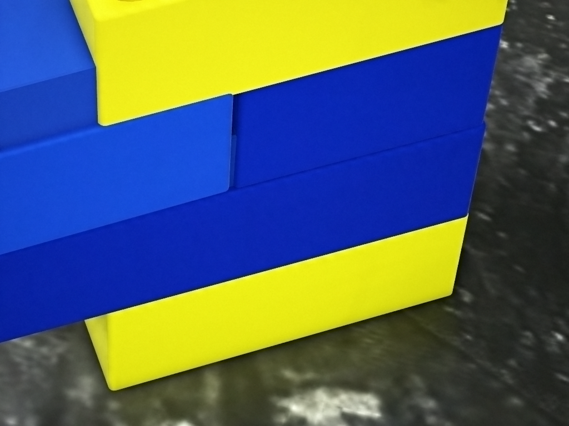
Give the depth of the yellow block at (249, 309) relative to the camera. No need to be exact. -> 58 centimetres
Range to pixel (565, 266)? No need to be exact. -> 62 centimetres
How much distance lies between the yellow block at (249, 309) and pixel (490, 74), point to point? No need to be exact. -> 9 centimetres
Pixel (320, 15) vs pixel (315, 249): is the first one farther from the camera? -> No
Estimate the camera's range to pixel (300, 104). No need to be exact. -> 51 centimetres
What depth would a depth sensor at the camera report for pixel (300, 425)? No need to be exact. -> 59 centimetres
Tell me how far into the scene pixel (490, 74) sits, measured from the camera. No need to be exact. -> 53 centimetres
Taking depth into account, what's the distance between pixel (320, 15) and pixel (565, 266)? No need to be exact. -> 16 centimetres
